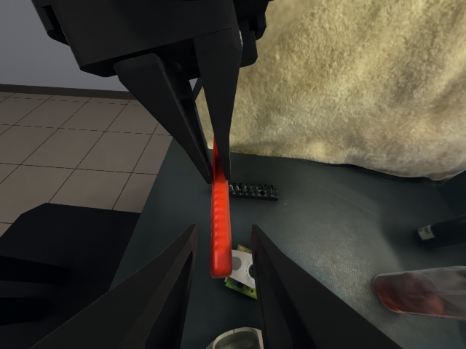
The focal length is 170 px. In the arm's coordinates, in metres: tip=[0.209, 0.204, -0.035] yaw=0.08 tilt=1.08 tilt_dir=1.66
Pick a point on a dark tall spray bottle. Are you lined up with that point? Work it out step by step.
Dark tall spray bottle: at (453, 228)
Going straight down, the gripper lands at: (224, 238)
Offset right in the picture ≈ 0.228 m
Offset up in the picture ≈ 0.021 m
Picture right, in the arm's axes = (cos(yaw), sin(yaw)) = (cos(0.08), sin(0.08)) = (0.997, 0.080)
Picture up, in the arm's axes = (-sin(yaw), cos(yaw)) = (-0.080, 0.997)
Move = offset right × picture right + offset up × picture up = 0.228 × (0.997, 0.080) + 0.021 × (-0.080, 0.997) = (0.226, 0.039) m
Target = tip + move = (0.209, 0.204) + (0.226, 0.039) = (0.435, 0.243) m
Length of the move = √(0.226² + 0.039²) = 0.229 m
Lined up (within 0.02 m)? 0.229 ≥ 0.02, so no
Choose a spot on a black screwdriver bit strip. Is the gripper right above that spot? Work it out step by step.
Black screwdriver bit strip: at (246, 192)
Going straight down, the gripper lands at: (224, 238)
Offset right in the picture ≈ 0.025 m
Offset up in the picture ≈ 0.079 m
Picture right, in the arm's axes = (cos(yaw), sin(yaw)) = (cos(0.08), sin(0.08)) = (0.997, 0.080)
Picture up, in the arm's axes = (-sin(yaw), cos(yaw)) = (-0.080, 0.997)
Move = offset right × picture right + offset up × picture up = 0.025 × (0.997, 0.080) + 0.079 × (-0.080, 0.997) = (0.019, 0.081) m
Target = tip + move = (0.209, 0.204) + (0.019, 0.081) = (0.228, 0.285) m
Length of the move = √(0.019² + 0.081²) = 0.083 m
Lined up (within 0.02 m)? 0.083 ≥ 0.02, so no
